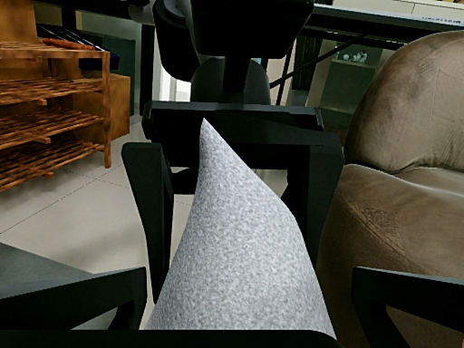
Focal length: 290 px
nearer jaws pixel [203, 89] vs pixel [457, 225]: pixel [203, 89]
pixel [150, 129] sideways distance from gripper: 5.2 cm left
pixel [150, 129] along-axis offset from the fingertips: 5.6 cm
